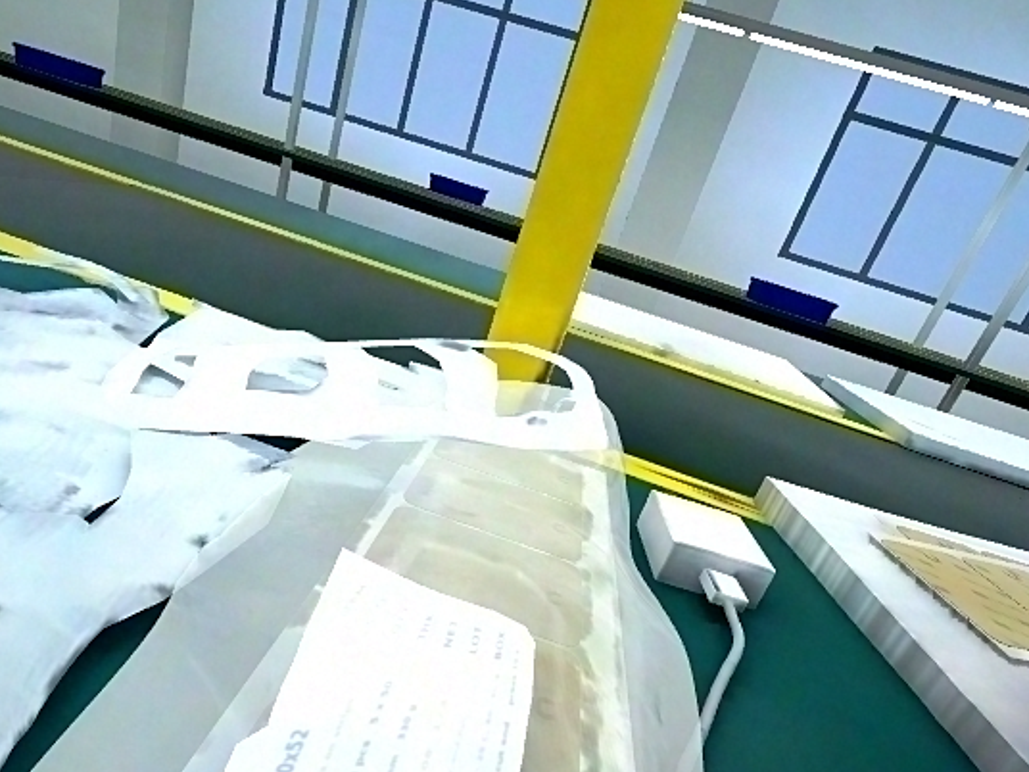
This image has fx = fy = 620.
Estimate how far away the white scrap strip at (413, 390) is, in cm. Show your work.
True span ~ 21.5 cm
Opposite edges: (105, 375), (596, 399)
Span in pixels = sqrt((596 - 105)**2 + (399 - 375)**2) = 492 px
Distance = focal length * true span / span in pixels = 620 * 21.5 / 492 = 27.1 cm
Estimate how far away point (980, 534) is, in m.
0.509
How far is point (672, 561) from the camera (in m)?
0.277
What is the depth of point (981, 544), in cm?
39.9
